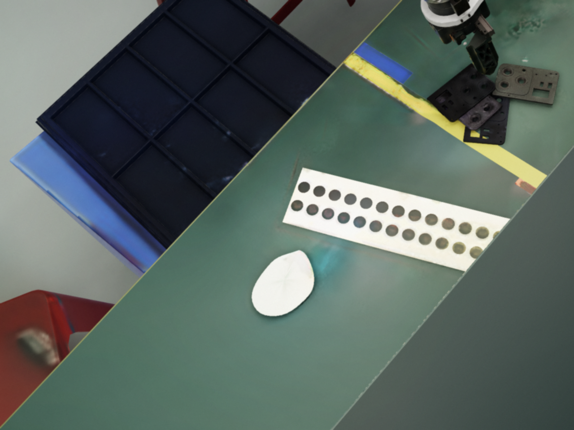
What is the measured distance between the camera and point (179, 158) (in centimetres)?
136.7

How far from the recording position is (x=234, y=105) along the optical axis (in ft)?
4.548

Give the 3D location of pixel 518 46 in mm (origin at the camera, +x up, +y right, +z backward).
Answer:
(217, 299, -1095)

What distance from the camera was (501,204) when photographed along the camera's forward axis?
40.04 inches

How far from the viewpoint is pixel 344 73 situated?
3.710 feet

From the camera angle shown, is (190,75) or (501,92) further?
(190,75)

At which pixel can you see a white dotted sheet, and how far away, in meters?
[352,220], 1.044 meters

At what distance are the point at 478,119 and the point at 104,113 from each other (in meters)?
0.664

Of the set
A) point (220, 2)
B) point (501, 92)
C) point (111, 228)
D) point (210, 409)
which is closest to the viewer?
point (210, 409)

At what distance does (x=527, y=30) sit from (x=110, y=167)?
68.3 centimetres

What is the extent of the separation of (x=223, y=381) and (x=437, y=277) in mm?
280

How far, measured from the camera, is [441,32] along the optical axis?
3.092 ft

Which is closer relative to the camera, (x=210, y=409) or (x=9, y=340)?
(x=210, y=409)

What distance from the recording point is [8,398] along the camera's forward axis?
53.73 inches

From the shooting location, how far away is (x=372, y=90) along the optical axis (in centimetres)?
111.2

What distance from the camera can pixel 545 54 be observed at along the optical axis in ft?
3.554

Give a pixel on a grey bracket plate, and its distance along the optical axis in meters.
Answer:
[528, 75], 1.071 meters

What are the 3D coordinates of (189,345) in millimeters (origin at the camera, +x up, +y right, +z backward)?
(-158, -118, -1025)

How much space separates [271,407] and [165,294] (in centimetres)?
19.9

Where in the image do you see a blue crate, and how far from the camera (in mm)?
(107, 223), 1358 mm

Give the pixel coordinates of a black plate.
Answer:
(461,99)
